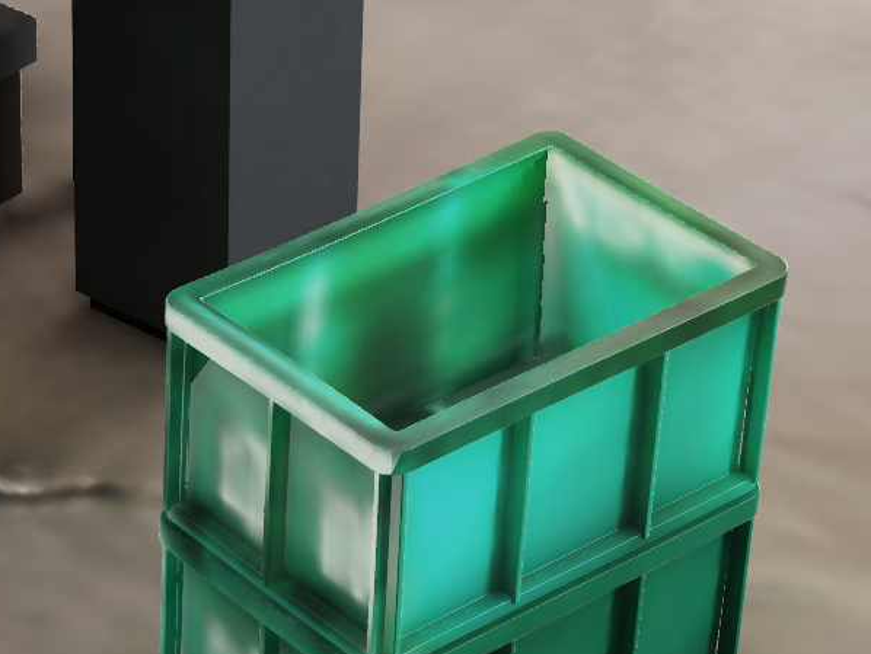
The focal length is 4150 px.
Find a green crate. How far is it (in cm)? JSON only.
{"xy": [329, 471], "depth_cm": 217.6}
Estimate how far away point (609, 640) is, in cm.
233.4
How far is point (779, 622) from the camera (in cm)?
249.3
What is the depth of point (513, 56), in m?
3.091
